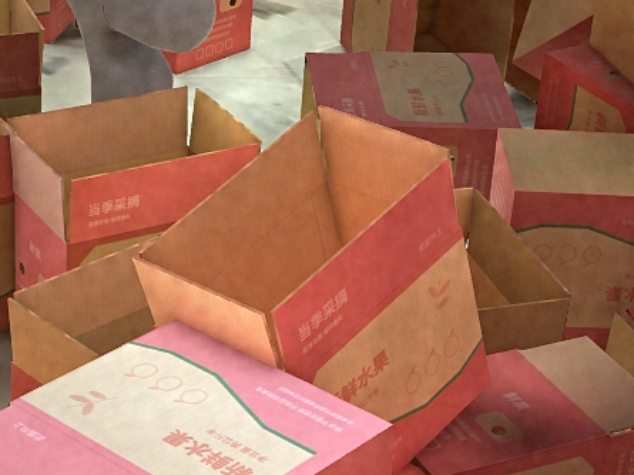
Question: Of the two, the empty red carton at (341, 255) and the spot at pixel (609, 327), which is closest to the camera? Use a full sentence.
Answer: Of the empty red carton at (341, 255) and the spot at pixel (609, 327), the lower depth value goes to the empty red carton at (341, 255).

Question: Is the spot at pixel (606, 330) at less than 100 cm from the camera? Return a boolean.
Answer: false

Question: Can you see whether the spot at pixel (482, 223) or the spot at pixel (284, 330) is farther from the camera? Use a full sentence.
Answer: In this photo, of the spot at pixel (482, 223) and the spot at pixel (284, 330), the more distant one is the spot at pixel (482, 223).

Question: Any idea how far the spot at pixel (609, 327) is from the empty red carton at (341, 255)? Use a full sentence.
Answer: As the crow flies, the spot at pixel (609, 327) to the empty red carton at (341, 255) is 82 cm.

Question: Give the 3D distance separating the spot at pixel (606, 330) and the spot at pixel (284, 330). Use a full sentence.
Answer: Taking depth into account, the spot at pixel (606, 330) and the spot at pixel (284, 330) are 86 cm apart.

Question: Is the spot at pixel (534, 275) at a shallower depth than the spot at pixel (428, 155)? Return a boolean.
Answer: false

